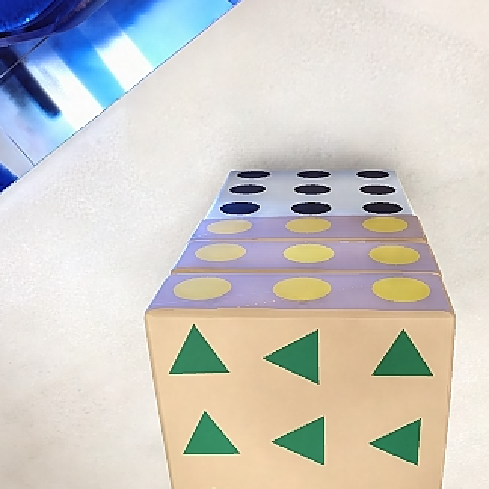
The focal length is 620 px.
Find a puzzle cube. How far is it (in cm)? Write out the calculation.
Location: (305, 400)
Endpoints: (152, 378), (452, 378)
Span in pixels = 452 − 152 = 300 px
Actual span ≈ 5.7 cm
Depth = focal length × actual span / span in pixels = 620 × 5.7 / 300 = 11.8 cm
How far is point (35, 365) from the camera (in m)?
0.251
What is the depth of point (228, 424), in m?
0.123
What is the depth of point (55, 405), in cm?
26.0
